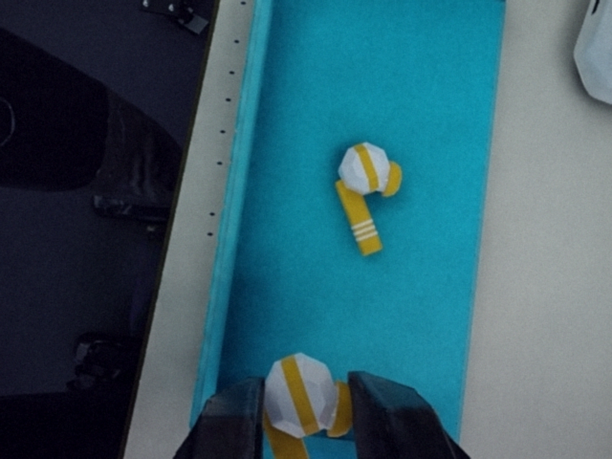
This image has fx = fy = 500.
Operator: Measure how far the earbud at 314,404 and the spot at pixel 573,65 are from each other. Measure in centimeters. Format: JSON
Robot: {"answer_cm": 14.2}
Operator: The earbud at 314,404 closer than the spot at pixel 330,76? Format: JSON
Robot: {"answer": true}
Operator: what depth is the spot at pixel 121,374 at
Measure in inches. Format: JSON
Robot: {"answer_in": 20.9}
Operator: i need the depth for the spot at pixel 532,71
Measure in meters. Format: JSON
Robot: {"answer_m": 0.164}
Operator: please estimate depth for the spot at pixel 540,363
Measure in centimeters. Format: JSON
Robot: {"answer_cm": 15.6}
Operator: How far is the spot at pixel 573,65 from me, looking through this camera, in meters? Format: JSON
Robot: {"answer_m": 0.165}
